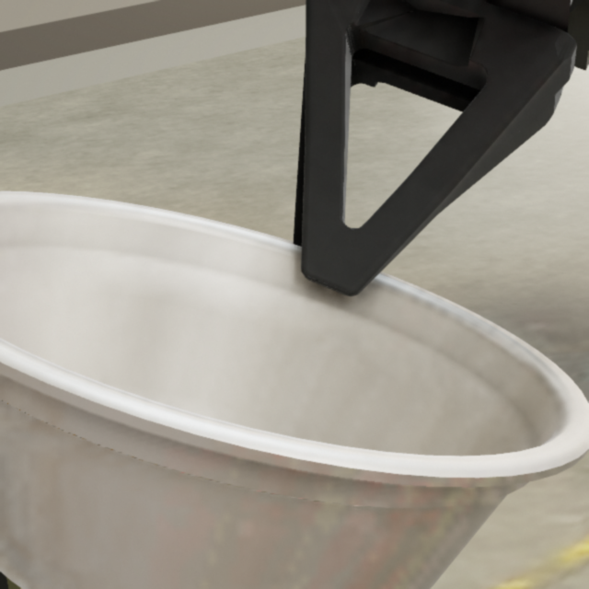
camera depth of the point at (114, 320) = 0.353 m.
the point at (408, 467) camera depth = 0.237 m.
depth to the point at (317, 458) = 0.231 m.
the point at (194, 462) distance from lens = 0.237 m.
